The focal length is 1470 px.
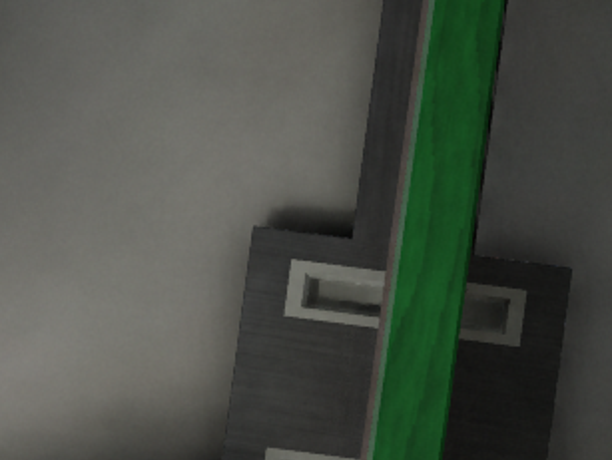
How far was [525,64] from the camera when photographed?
321mm

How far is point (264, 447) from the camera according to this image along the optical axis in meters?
0.308

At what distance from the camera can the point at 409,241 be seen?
212mm

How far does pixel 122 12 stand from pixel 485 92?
5.17 inches

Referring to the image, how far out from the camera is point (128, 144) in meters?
0.322

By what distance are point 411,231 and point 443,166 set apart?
0.034 feet

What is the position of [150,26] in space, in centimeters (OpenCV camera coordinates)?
(-3.3, -4.4, 32.4)

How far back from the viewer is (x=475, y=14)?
21.4cm

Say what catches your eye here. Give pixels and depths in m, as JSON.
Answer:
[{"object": "plank", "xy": [455, 168], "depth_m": 0.212}]

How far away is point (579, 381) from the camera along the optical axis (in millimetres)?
315

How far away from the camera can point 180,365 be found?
31.8 cm

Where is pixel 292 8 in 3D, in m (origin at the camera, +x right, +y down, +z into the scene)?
(-0.003, -0.048, 0.323)

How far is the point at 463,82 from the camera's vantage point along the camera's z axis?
0.213 meters
